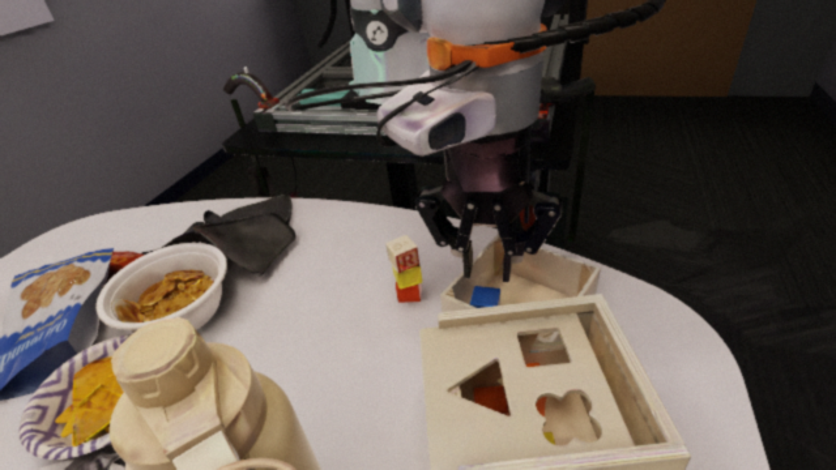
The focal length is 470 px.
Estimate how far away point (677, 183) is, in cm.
206.3
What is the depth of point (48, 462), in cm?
47.3
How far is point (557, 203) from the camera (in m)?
0.421
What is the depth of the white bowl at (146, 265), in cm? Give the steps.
Real span ~ 15.6 cm
Edge pixels: (101, 290), (222, 285)
Span in the image = sqrt((222 - 101)**2 + (290 - 285)**2) = 121 px
Depth = focal length * real span / span in the image = 470 * 15.6 / 121 = 60.6 cm
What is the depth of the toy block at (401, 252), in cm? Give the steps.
Real span ~ 3.9 cm
Edge pixels: (396, 238), (408, 268)
Span in the image = sqrt((408 - 396)**2 + (268 - 238)**2) = 32 px
Depth = focal length * real span / span in the image = 470 * 3.9 / 32 = 57.3 cm
